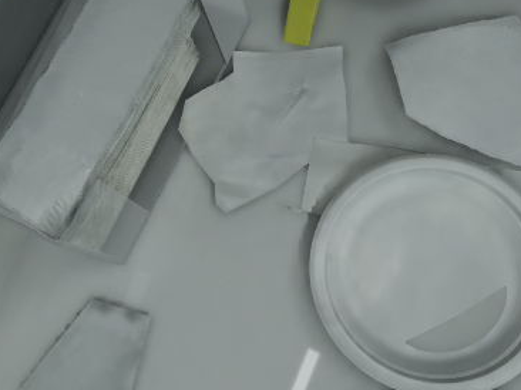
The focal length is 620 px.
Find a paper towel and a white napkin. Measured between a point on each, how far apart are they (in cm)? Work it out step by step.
Paper towel: pixel (227, 121), depth: about 65.7 cm
White napkin: pixel (467, 96), depth: about 62.2 cm
Gap across the image: about 24.5 cm
Depth gap = 65.7 - 62.2 = 3.5 cm
Total distance = sqrt(gap across the image^2 + depth gap^2) = sqrt(24.5^2 + 3.5^2) = 24.7 cm
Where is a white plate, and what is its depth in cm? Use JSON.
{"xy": [366, 249], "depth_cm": 60.8}
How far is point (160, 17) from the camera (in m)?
0.537
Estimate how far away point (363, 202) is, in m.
0.608
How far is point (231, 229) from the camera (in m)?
0.634
